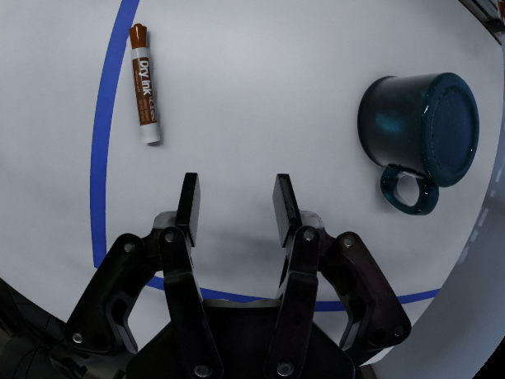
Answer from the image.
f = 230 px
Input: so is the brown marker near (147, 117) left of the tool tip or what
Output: yes
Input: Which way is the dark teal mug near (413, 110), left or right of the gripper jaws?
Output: right
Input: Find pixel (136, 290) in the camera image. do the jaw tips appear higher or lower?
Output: higher
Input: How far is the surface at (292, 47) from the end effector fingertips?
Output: around 15 centimeters
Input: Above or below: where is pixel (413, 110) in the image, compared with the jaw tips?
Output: above
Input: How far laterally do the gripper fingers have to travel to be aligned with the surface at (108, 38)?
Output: 14 centimeters to the left
